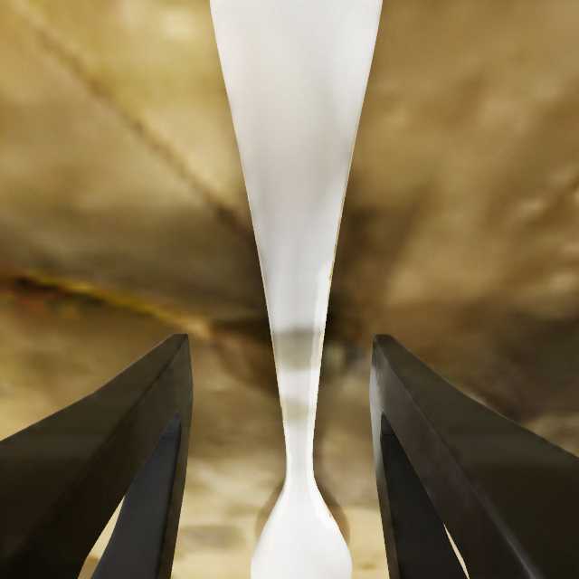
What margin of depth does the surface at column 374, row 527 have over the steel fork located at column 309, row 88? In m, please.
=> 0.101
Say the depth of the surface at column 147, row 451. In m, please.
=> 0.091
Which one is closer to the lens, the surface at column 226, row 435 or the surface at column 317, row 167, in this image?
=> surface at column 317, row 167
